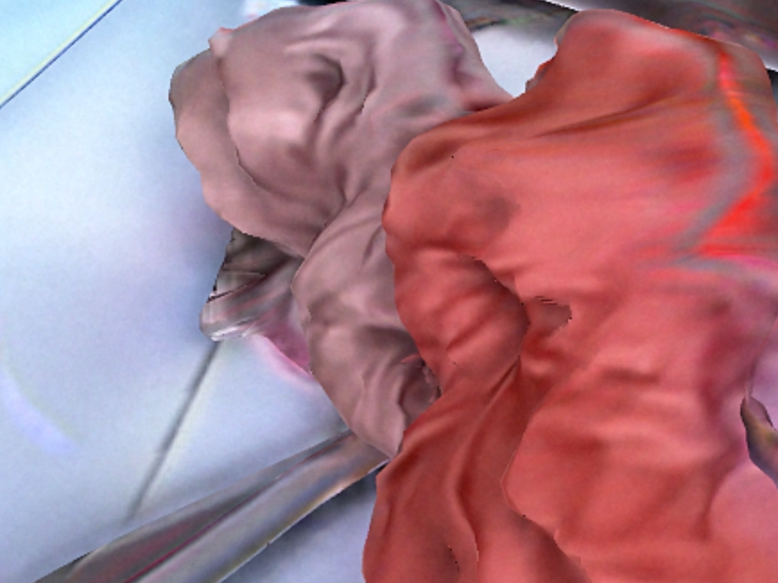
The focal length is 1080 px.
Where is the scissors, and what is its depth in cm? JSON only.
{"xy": [201, 528], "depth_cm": 21.7}
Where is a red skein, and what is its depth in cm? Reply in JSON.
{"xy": [511, 261], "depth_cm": 17.5}
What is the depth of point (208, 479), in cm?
23.0
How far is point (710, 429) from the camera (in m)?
0.15
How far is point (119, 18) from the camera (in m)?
0.31
